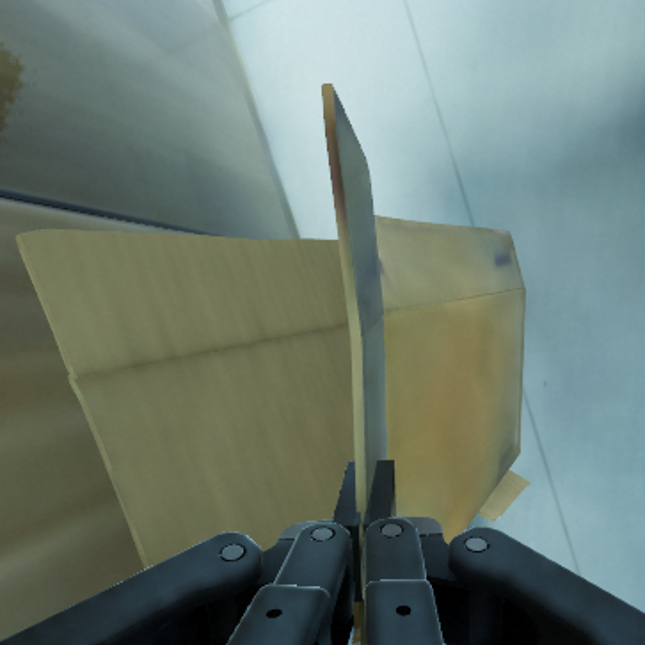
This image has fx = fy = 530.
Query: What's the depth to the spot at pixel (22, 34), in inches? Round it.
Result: 13
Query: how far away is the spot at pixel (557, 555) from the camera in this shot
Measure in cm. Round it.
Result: 51
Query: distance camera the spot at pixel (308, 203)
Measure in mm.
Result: 604
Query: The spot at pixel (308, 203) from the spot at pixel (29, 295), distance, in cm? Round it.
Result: 38
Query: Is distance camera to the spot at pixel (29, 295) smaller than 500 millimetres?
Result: Yes
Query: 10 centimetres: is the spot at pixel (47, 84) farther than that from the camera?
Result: Yes
